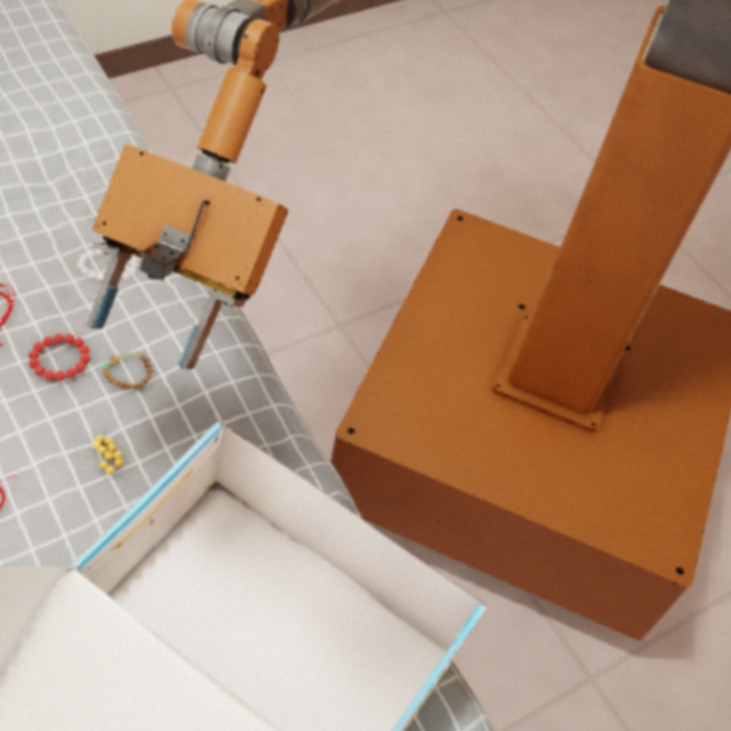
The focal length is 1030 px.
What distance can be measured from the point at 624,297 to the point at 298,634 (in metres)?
0.655

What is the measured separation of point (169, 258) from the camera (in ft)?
2.971

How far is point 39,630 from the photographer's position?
3.240 feet

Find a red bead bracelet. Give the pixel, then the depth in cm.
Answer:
(48, 342), 129.1 cm

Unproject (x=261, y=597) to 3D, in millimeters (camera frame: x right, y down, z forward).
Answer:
(-113, 253, 1136)

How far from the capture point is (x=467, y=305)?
1.776 meters

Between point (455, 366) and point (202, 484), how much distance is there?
0.625 meters

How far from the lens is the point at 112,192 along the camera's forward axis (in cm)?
93.7

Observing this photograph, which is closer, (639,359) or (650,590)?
(650,590)

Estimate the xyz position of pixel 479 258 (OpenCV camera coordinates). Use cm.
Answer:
(20.2, -19.1, 184.5)

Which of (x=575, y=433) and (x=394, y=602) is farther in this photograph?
(x=575, y=433)

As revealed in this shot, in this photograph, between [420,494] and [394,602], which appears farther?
[420,494]

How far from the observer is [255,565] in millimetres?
1159

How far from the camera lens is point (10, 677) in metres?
0.987

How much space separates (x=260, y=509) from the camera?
3.931 ft

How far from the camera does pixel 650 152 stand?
4.089ft

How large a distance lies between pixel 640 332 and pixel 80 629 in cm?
114.0

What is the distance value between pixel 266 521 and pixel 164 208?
0.425 m
